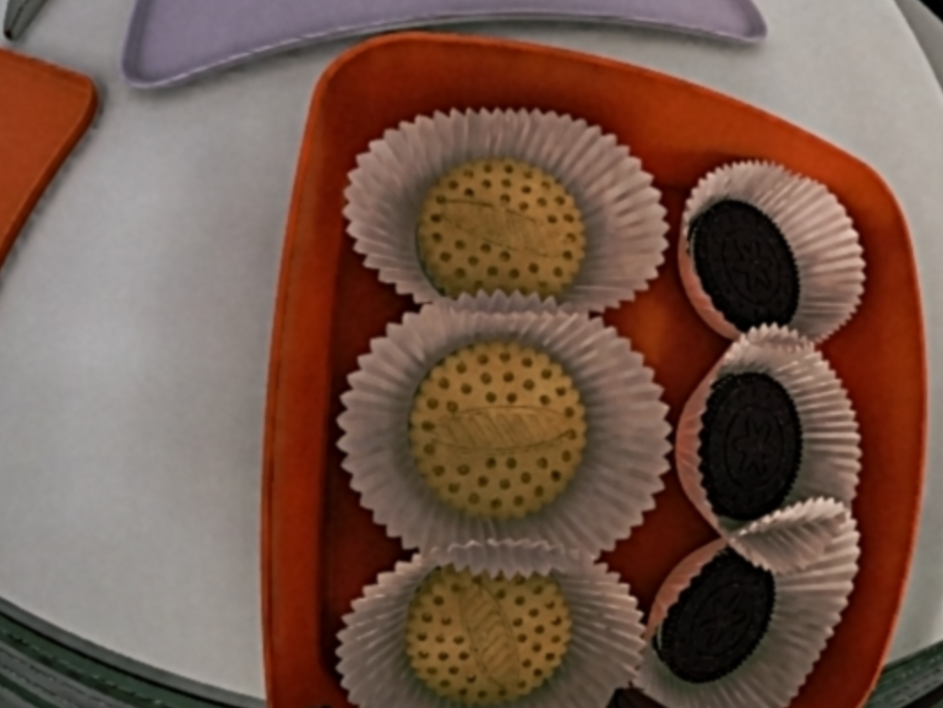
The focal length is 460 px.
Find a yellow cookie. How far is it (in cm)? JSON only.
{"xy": [514, 463], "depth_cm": 12.2}
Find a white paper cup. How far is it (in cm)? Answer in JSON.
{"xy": [627, 209], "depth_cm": 11.4}
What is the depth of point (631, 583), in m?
0.133
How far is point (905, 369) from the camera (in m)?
0.093
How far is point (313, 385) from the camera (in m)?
0.116
